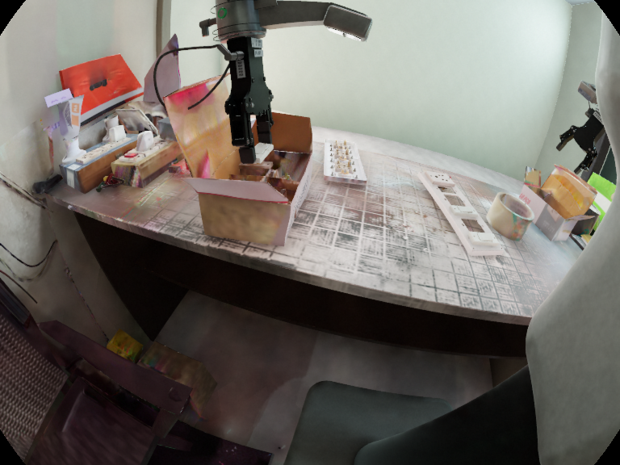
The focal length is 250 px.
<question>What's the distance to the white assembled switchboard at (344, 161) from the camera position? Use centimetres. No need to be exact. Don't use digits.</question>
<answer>Fifty-one centimetres.</answer>
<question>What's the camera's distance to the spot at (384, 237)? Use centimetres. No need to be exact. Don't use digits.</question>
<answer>Thirty-four centimetres.</answer>
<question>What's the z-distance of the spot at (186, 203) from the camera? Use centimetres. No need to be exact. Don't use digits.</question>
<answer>Thirty-seven centimetres.</answer>
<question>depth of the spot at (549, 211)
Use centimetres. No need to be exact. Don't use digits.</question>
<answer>Thirty-nine centimetres.</answer>
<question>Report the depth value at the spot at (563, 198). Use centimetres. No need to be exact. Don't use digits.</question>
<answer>Forty-one centimetres.</answer>
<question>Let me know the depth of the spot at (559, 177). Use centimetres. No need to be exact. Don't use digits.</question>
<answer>Forty-two centimetres.</answer>
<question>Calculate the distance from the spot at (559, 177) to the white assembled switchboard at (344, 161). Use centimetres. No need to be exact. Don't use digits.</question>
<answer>Fifty-nine centimetres.</answer>
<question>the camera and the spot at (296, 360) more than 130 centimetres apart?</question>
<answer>No.</answer>
